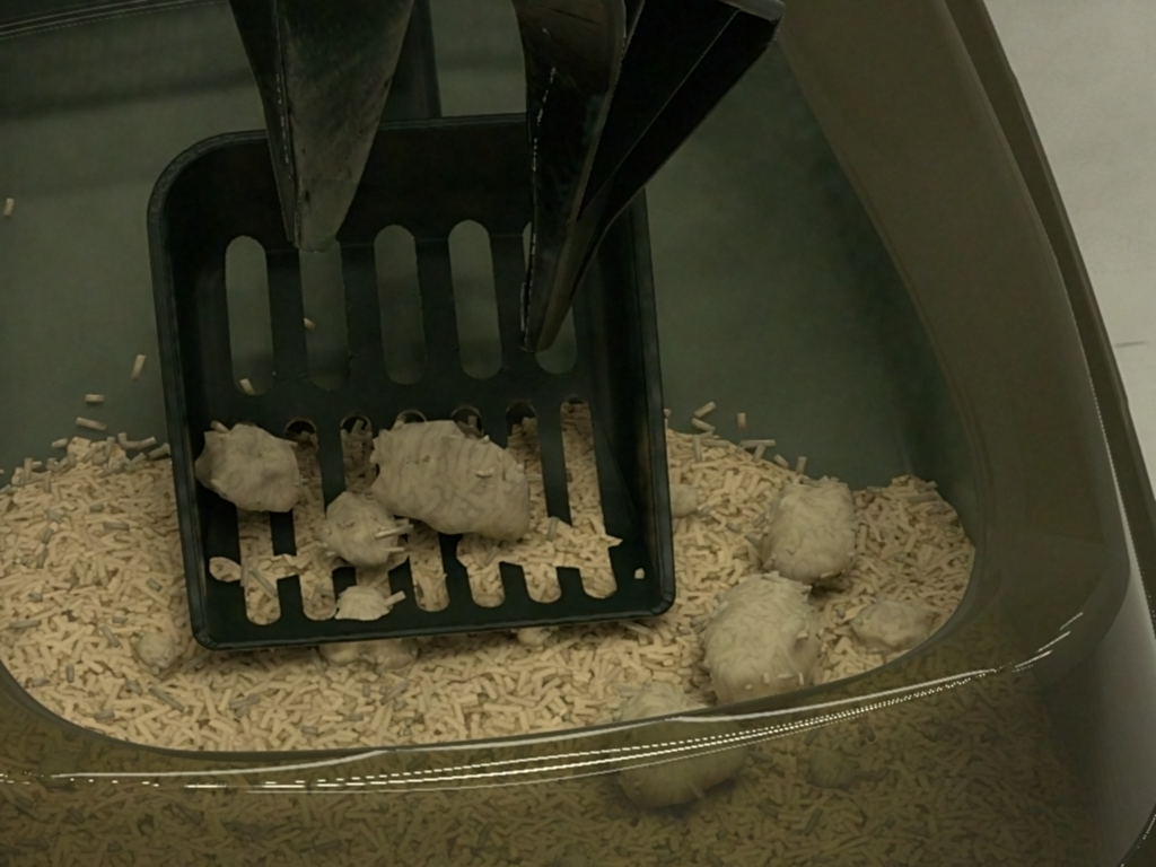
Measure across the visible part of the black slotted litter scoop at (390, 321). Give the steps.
True span ≈ 10.2 cm
Edges: (158, 342), (654, 298)
Span in the image = √((654 - 158)² + (342 - 298)²) = 498 px
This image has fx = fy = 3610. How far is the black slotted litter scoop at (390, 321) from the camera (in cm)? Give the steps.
Distance from the camera = focal length · true span / span in the image = 3610 · 10.2 / 498 = 73.9 cm
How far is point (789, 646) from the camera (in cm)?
70.0
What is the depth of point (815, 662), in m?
0.719
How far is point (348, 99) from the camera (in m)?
0.693
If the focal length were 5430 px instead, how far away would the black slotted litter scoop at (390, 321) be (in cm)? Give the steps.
Distance from the camera = focal length · true span / span in the image = 5430 · 10.2 / 498 = 111.2 cm
